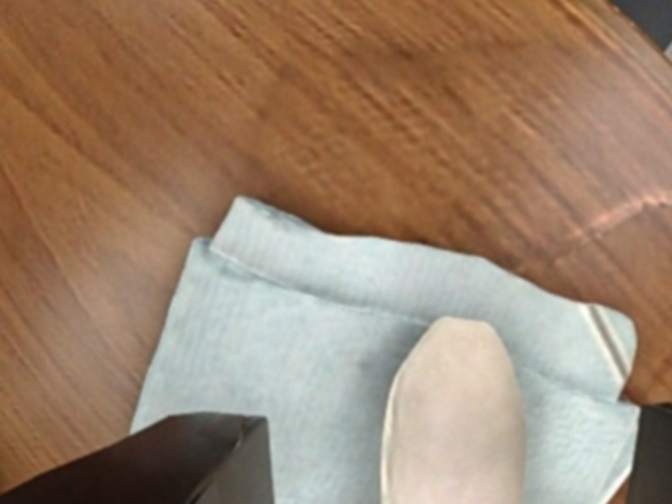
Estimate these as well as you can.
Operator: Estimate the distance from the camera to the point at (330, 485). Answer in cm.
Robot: 10.1 cm
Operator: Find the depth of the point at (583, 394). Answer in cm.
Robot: 9.4 cm
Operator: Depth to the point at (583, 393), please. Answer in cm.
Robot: 9.6 cm
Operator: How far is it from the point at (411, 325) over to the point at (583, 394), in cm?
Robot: 4.1 cm
